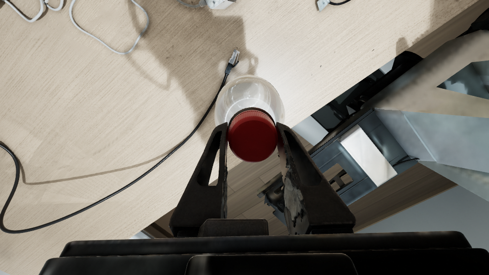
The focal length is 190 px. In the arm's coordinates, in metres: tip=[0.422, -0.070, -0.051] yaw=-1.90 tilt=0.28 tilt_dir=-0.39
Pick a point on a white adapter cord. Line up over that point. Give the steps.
White adapter cord: at (140, 6)
Going straight down, the gripper lands at: (249, 116)
Offset right in the picture ≈ -0.148 m
Offset up in the picture ≈ 0.106 m
Picture right, in the arm's axes = (cos(yaw), sin(yaw)) = (cos(-1.90), sin(-1.90)) = (-0.323, -0.946)
Picture up, in the arm's axes = (-sin(yaw), cos(yaw)) = (0.946, -0.323)
Move = offset right · picture right + offset up · picture up = -0.148 · (-0.323, -0.946) + 0.106 · (0.946, -0.323) = (0.148, 0.106) m
Target = tip + move = (0.422, -0.070) + (0.148, 0.106) = (0.570, 0.036) m
Distance to move = √(0.148² + 0.106²) = 0.182 m
Lined up to begin with (within 0.02 m)? 0.182 ≥ 0.02, so no
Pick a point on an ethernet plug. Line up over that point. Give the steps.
Ethernet plug: at (229, 65)
Going straight down, the gripper lands at: (249, 116)
Offset right in the picture ≈ -0.021 m
Offset up in the picture ≈ 0.025 m
Picture right, in the arm's axes = (cos(yaw), sin(yaw)) = (cos(-1.90), sin(-1.90)) = (-0.323, -0.946)
Picture up, in the arm's axes = (-sin(yaw), cos(yaw)) = (0.946, -0.323)
Move = offset right · picture right + offset up · picture up = -0.021 · (-0.323, -0.946) + 0.025 · (0.946, -0.323) = (0.030, 0.012) m
Target = tip + move = (0.422, -0.070) + (0.030, 0.012) = (0.452, -0.058) m
Distance to move = √(0.030² + 0.012²) = 0.032 m
Lined up to begin with (within 0.02 m)? 0.032 ≥ 0.02, so no
